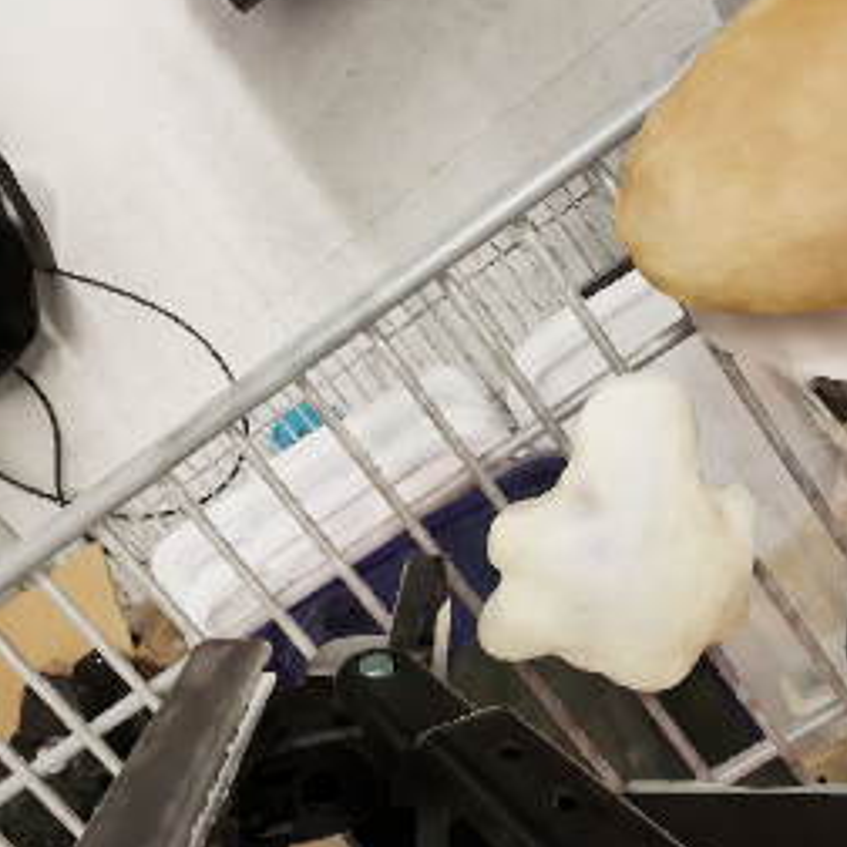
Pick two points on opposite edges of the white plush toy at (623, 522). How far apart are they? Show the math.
Physical size ≈ 6.3 cm
Opposite edges: (606, 674), (642, 370)
Size in the image = √((642 − 606)² + (674 − 370)²) = 306 px
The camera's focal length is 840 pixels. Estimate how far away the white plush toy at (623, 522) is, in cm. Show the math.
Depth = focal length × physical size ÷ size in the image = 840 × 6.3 ÷ 306 = 17.3 cm
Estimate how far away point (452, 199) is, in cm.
88.8
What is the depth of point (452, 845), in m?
0.092
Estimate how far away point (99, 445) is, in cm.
95.5
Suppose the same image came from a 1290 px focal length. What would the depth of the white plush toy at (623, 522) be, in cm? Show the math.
Depth = focal length × physical size ÷ size in the image = 1290 × 6.3 ÷ 306 = 26.6 cm
